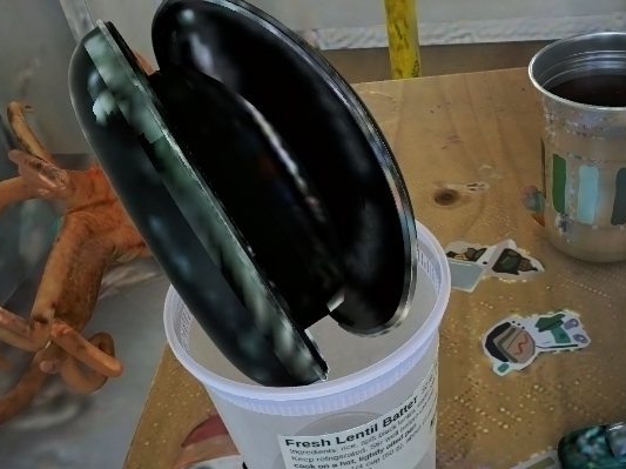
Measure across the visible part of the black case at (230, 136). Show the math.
Real size ≈ 16.0 cm
Edge pixels: (153, 16), (360, 337)
Size in pixels = √((360 − 153)² + (337 − 16)²) = 382 px
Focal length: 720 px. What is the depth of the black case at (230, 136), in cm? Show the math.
Depth = focal length × real size / size in pixels = 720 × 16.0 / 382 = 30.2 cm
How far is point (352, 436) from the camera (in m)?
0.273
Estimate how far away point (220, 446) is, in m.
0.408
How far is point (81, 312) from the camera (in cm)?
116.8
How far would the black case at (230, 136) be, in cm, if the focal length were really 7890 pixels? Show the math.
Depth = focal length × real size / size in pixels = 7890 × 16.0 / 382 = 330.5 cm
